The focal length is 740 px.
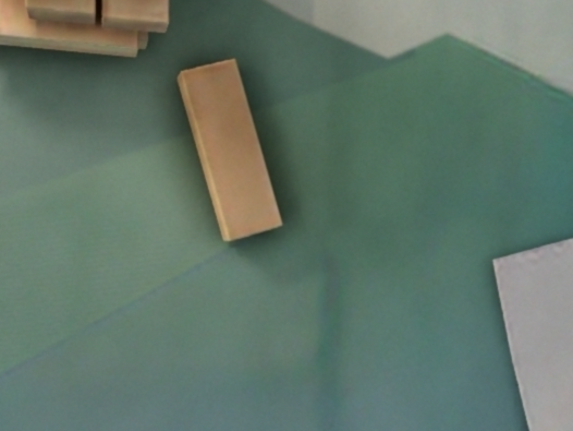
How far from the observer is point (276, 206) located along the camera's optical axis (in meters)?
0.320

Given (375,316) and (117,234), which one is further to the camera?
(375,316)

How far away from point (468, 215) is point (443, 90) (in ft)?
0.205

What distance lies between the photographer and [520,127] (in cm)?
37.0

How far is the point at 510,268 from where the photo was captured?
362 mm

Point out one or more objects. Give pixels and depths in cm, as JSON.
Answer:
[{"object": "wooden block", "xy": [230, 155], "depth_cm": 31.6}]

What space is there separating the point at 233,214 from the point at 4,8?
12.0cm

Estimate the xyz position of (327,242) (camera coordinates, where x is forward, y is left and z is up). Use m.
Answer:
(0.342, -0.019, -0.013)

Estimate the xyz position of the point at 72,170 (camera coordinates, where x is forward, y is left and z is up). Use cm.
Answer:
(31.4, 9.1, 1.9)

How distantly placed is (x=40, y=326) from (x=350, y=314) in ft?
0.448

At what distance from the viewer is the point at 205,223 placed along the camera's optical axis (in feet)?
1.076

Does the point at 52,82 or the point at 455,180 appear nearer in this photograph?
the point at 52,82

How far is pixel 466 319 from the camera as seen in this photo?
359 millimetres

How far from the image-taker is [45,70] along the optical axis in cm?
31.3

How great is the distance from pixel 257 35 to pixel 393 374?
0.170 m

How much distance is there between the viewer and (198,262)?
327 mm

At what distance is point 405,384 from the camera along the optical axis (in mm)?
350
